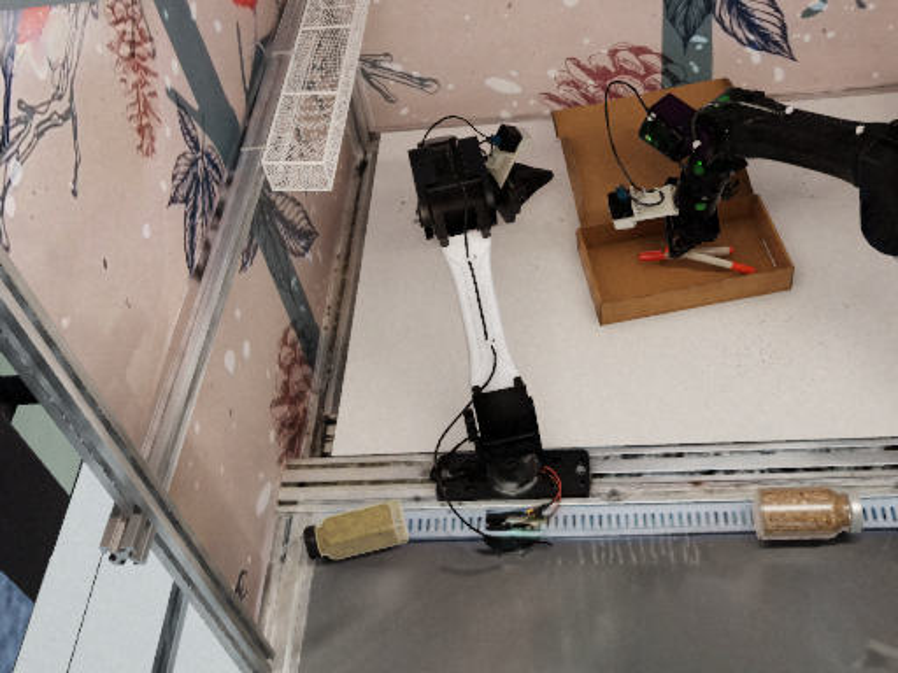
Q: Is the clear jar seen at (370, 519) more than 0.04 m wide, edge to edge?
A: yes
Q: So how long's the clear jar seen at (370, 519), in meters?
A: 0.1 m
